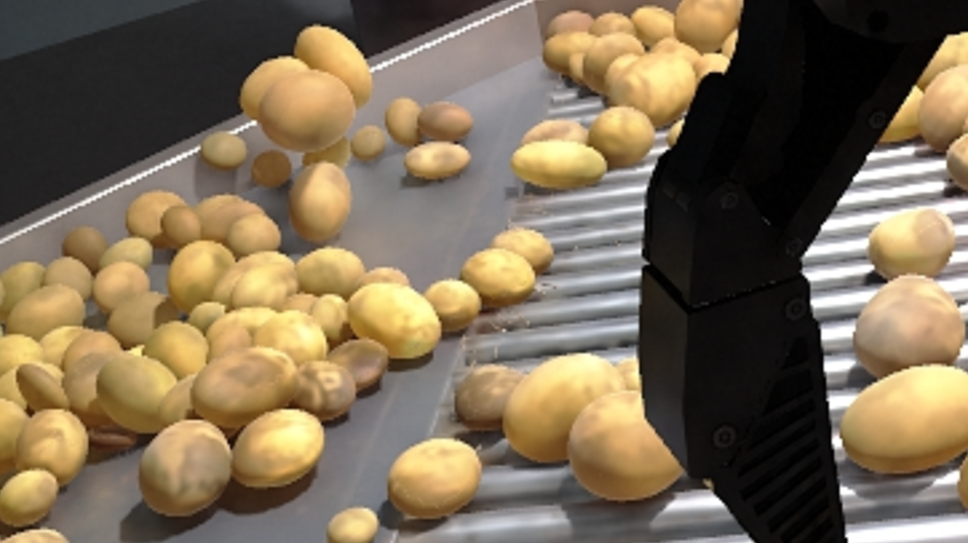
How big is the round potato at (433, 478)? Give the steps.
Real span ≈ 3.8 cm
Edges: (387, 478), (481, 478)
Apparent span = 481 − 387 = 94 px
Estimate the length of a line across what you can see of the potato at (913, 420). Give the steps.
Real span ≈ 3.8 cm
Edges: (897, 372), (929, 468)
Apparent span = √((929 − 897)² + (468 − 372)²) = 101 px
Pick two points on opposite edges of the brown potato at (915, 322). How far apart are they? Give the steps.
Real span ≈ 4.4 cm
Edges: (853, 335), (959, 314)
Apparent span = √((959 − 853)² + (335 − 314)²) = 108 px
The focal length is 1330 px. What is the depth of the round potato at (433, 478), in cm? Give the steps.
Depth = focal length × real span / apparent span = 1330 × 3.8 / 94 = 53.8 cm
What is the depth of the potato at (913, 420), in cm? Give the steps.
Depth = focal length × real span / apparent span = 1330 × 3.8 / 101 = 50.0 cm
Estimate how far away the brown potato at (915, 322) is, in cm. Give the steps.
Depth = focal length × real span / apparent span = 1330 × 4.4 / 108 = 54.2 cm
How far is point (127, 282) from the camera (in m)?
0.854
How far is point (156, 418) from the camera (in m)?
0.664
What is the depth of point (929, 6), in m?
0.214
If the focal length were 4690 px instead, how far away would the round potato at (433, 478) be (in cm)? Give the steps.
Depth = focal length × real span / apparent span = 4690 × 3.8 / 94 = 189.6 cm
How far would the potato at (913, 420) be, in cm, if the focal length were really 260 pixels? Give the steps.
Depth = focal length × real span / apparent span = 260 × 3.8 / 101 = 9.8 cm
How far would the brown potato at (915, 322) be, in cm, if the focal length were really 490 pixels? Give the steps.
Depth = focal length × real span / apparent span = 490 × 4.4 / 108 = 20.0 cm
